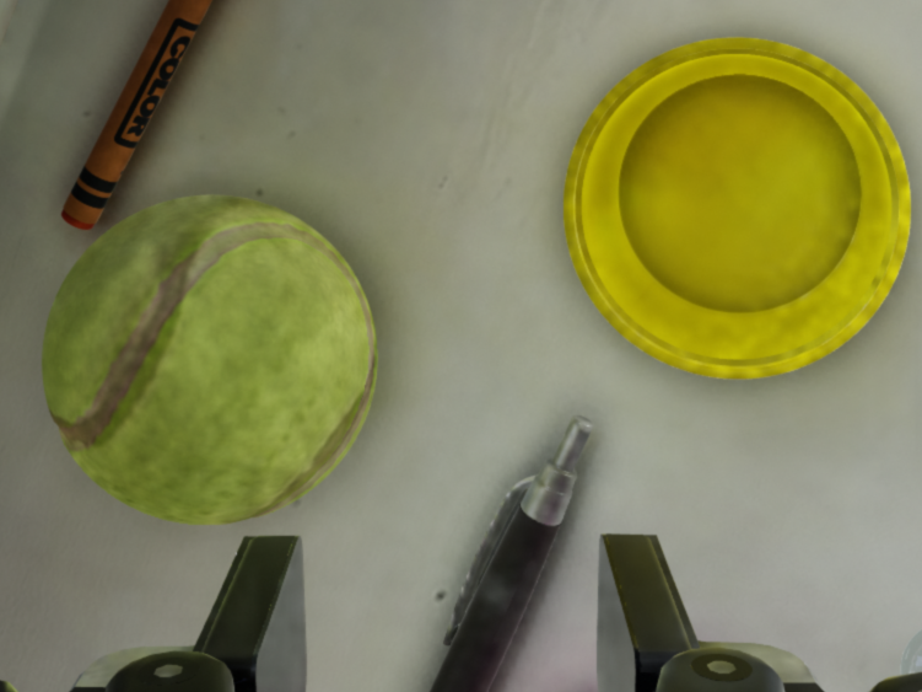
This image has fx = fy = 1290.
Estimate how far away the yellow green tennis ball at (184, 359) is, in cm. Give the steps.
Actual size ≈ 6.1 cm
Edges: (42, 359), (378, 359)
Apparent size = 378 − 42 = 336 px
Depth = focal length × actual size ÷ apparent size = 1290 × 6.1 ÷ 336 = 23.4 cm
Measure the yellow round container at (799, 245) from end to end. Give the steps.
Actual size ≈ 5.9 cm
Edges: (563, 208), (910, 208)
Apparent size = 910 − 563 = 347 px
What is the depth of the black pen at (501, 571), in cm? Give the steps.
Actual size ≈ 1.4 cm
Edges: (474, 560), (535, 586)
Apparent size = √((535 − 474)² + (586 − 560)²) = 66 px
Depth = focal length × actual size ÷ apparent size = 1290 × 1.4 ÷ 66 = 27.4 cm
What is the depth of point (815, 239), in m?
0.249
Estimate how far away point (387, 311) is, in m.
0.277
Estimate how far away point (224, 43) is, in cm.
27.6
